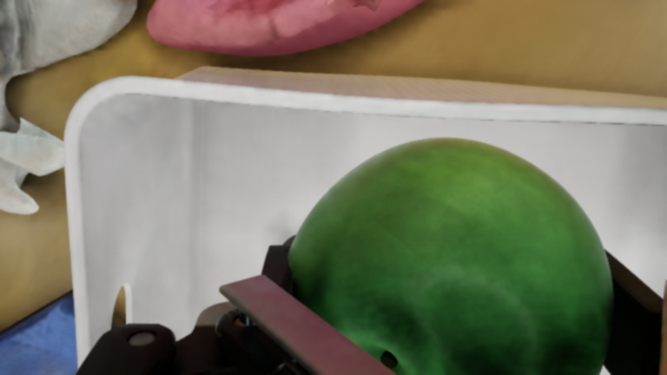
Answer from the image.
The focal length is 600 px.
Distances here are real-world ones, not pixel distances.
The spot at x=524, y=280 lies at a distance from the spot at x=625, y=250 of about 0.313 m.
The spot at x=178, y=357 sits 0.113 m from the camera.
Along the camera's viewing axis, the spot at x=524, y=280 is 0.116 m out.
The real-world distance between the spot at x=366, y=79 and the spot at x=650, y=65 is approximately 0.174 m.
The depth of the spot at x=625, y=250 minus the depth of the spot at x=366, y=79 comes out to 0.068 m.
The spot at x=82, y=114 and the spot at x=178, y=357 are 0.113 m apart.
